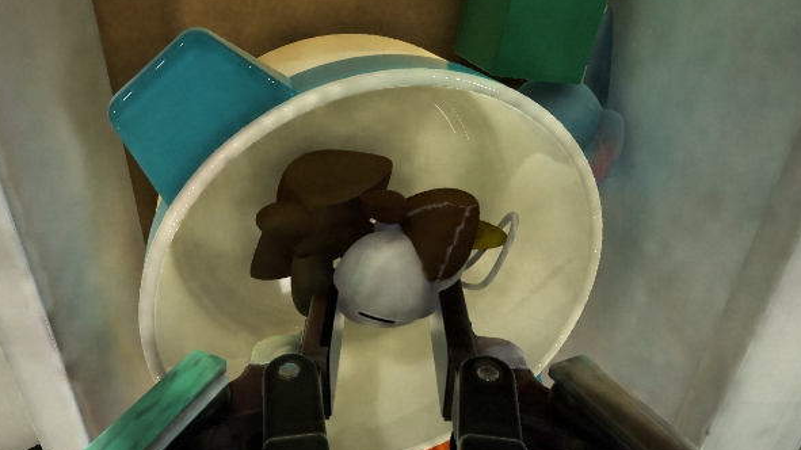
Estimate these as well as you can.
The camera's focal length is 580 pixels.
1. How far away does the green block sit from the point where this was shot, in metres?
0.156 m.
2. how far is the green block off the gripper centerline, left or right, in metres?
Right by 0.042 m.
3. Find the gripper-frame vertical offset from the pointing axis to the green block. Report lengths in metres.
Up by 0.075 m.
